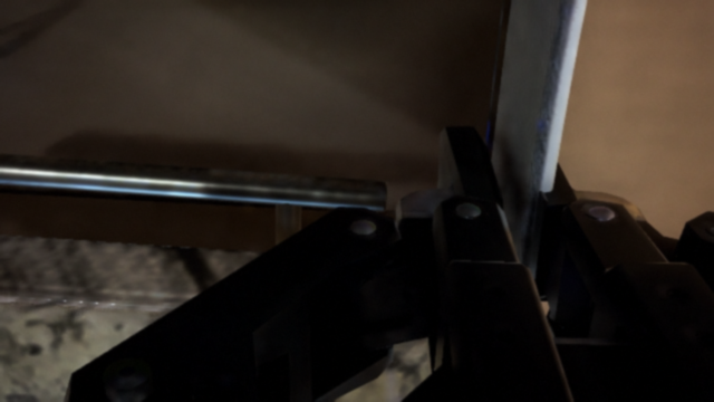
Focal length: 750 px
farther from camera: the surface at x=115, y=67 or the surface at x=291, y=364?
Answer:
the surface at x=115, y=67
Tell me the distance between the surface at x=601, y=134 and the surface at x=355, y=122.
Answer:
11.1 inches
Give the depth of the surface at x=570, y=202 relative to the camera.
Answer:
5.3 inches
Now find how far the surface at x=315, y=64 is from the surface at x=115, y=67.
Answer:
5.4 inches
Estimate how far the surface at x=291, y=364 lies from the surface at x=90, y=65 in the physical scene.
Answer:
17.8 inches
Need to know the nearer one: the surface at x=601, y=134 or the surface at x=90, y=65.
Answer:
the surface at x=601, y=134
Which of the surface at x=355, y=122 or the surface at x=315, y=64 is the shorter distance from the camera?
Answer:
the surface at x=355, y=122
